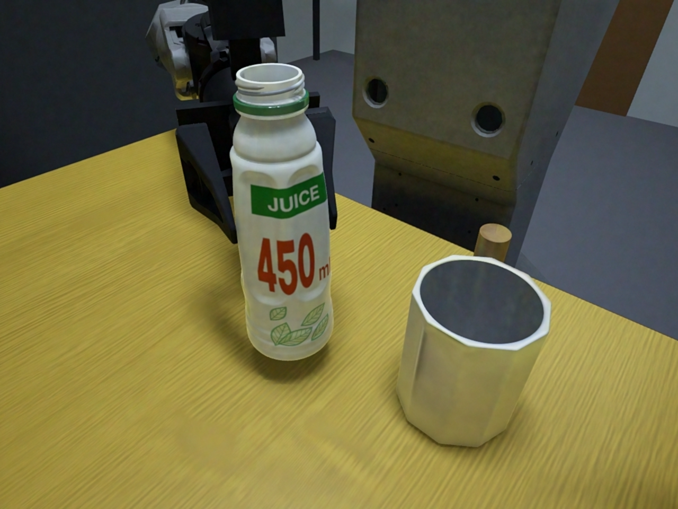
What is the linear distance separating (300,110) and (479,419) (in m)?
0.217

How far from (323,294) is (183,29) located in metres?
0.265

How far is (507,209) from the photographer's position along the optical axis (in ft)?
1.696

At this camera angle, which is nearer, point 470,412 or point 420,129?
point 470,412

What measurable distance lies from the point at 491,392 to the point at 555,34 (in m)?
0.292

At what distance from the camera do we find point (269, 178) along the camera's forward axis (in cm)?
24.9

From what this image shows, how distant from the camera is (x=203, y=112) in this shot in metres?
0.317

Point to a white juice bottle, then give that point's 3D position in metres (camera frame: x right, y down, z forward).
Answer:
(292,303), at (-0.030, 0.032, 0.301)

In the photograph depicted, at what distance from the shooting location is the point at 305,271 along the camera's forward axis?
0.292 meters

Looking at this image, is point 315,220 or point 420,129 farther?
point 420,129

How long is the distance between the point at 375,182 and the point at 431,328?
0.369 metres

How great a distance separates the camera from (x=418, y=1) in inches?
15.88

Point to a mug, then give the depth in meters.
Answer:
[457, 353], 0.260 meters

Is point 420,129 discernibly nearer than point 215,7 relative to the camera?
No

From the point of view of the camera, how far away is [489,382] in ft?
0.881

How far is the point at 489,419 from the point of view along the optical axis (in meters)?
0.291

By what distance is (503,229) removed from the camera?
0.336 metres

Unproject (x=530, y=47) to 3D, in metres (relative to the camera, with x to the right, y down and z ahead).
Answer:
(0.154, -0.166, 0.370)

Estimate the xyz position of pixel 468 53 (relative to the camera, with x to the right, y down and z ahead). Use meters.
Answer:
(0.113, -0.174, 0.400)
